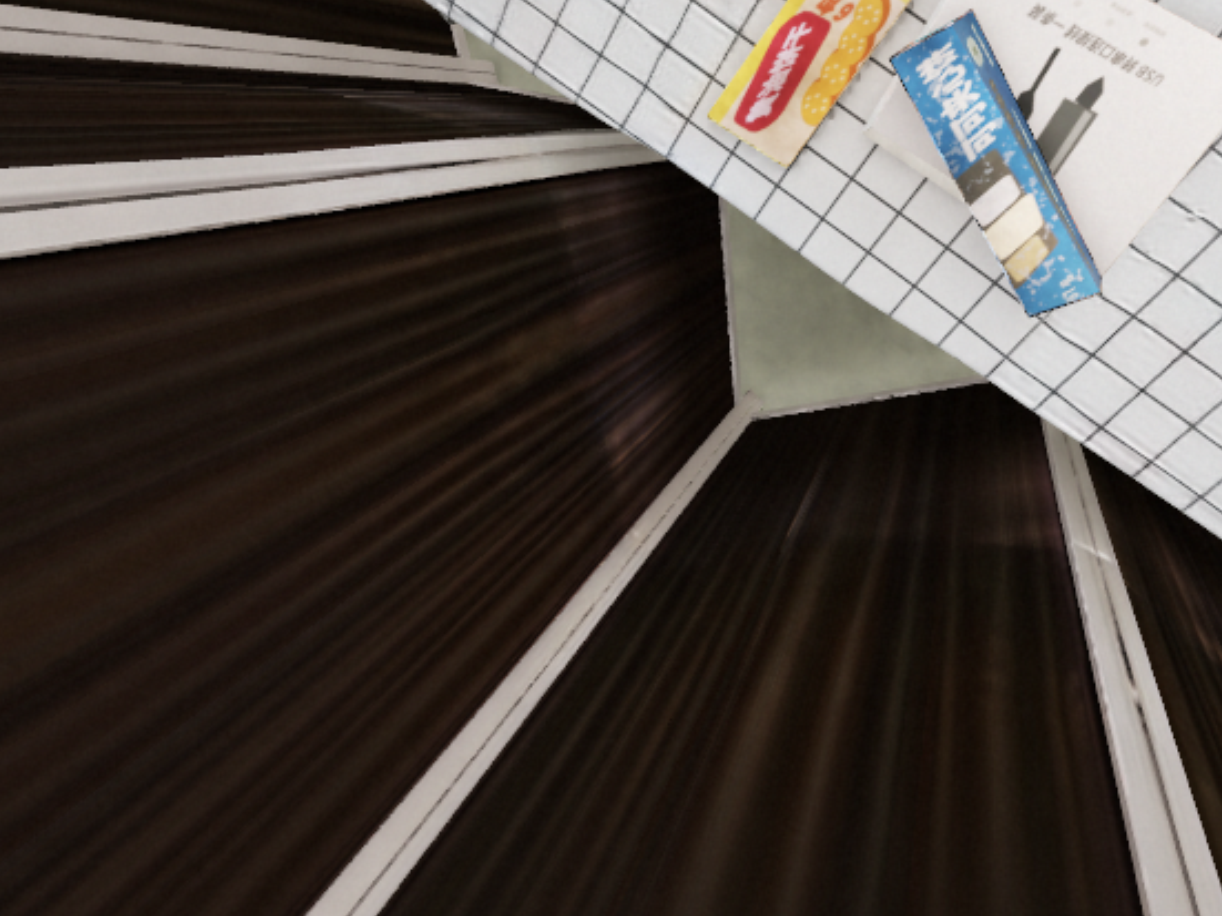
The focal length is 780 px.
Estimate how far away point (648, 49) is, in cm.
66.5
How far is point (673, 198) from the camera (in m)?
1.12
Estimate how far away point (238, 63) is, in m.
0.96
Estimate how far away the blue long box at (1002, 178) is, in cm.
52.3
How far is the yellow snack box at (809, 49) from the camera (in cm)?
60.7
